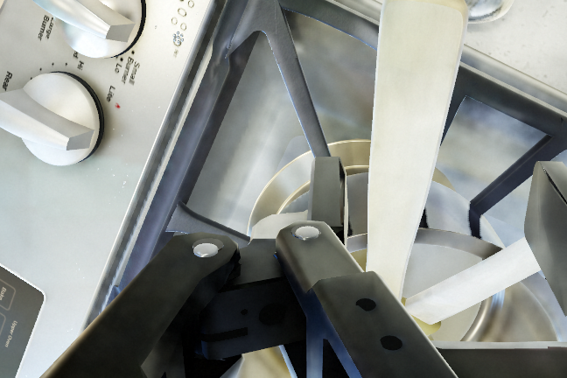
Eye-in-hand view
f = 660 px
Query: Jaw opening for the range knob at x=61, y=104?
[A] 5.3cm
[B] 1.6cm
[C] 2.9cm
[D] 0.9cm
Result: [A] 5.3cm
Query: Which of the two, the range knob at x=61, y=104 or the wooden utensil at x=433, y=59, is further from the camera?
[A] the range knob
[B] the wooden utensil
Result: [A] the range knob
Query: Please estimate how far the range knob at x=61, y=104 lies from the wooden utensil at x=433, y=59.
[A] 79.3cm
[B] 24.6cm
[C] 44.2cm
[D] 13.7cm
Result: [B] 24.6cm
